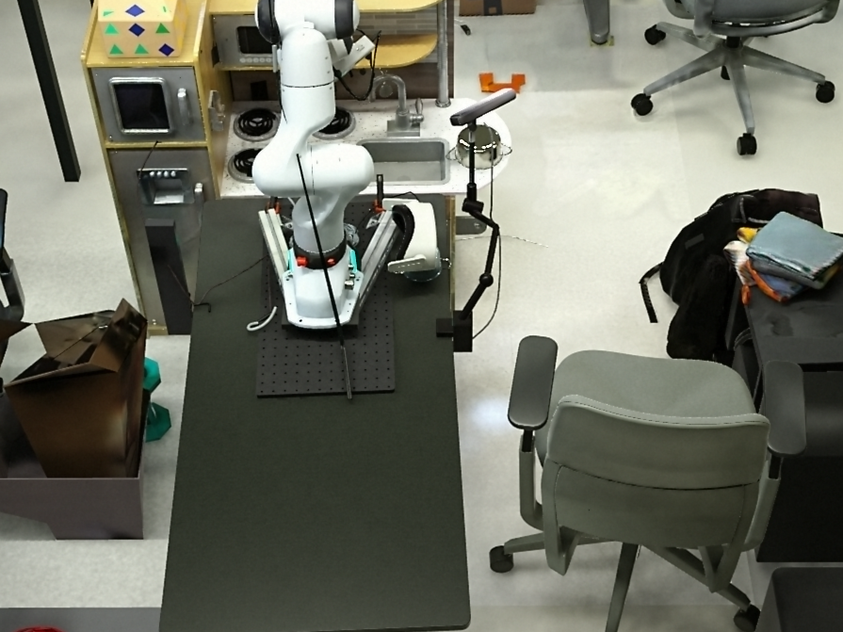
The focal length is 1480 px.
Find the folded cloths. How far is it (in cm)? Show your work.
Location: (787, 254)
Opposite edges: (737, 276), (838, 235)
Size in the image = √((838 - 737)² + (276 - 235)²) = 109 px
Real size ≈ 27.6 cm
Distance = focal length × real size / size in the image = 1480 × 27.6 / 109 = 374.8 cm
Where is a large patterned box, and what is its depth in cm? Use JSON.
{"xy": [153, 25], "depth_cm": 349.3}
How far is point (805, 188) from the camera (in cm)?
472.2
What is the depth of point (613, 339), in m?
4.287
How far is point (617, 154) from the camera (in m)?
4.835
